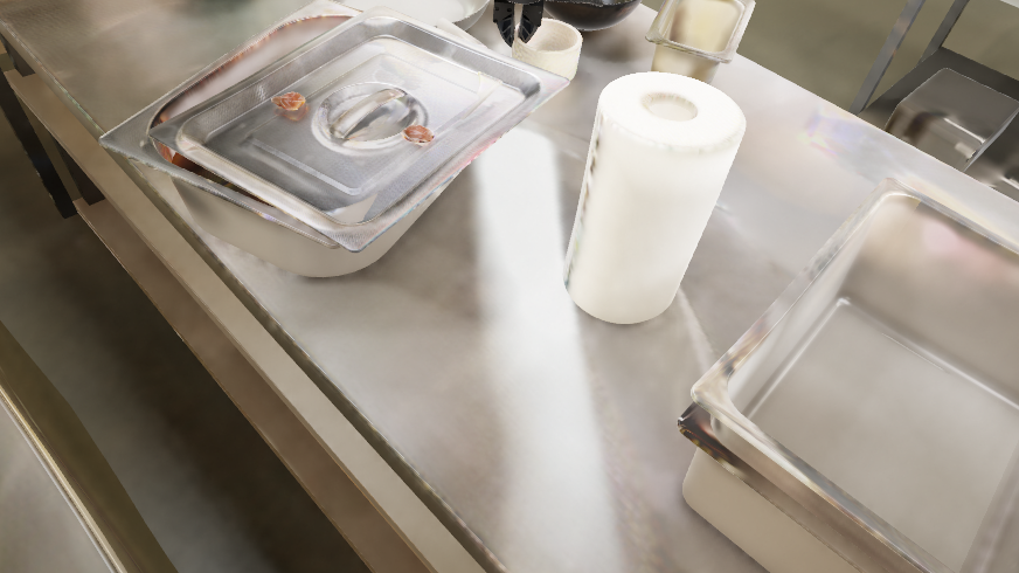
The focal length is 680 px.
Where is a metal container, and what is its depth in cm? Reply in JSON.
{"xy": [706, 39], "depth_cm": 95.8}
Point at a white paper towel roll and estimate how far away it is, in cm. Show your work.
Location: (642, 257)
Edge pixels: (591, 315), (687, 77)
Size in the image = √((687 - 591)² + (315 - 77)²) = 257 px
Actual size ≈ 22.8 cm
Distance from the camera = focal length · actual size / size in the image = 680 · 22.8 / 257 = 60.3 cm
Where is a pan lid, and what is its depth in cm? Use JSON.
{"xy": [347, 114], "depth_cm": 65.6}
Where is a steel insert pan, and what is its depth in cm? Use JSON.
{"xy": [764, 522], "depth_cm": 46.8}
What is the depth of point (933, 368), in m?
0.619
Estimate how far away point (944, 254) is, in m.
0.587
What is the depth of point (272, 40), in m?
0.750
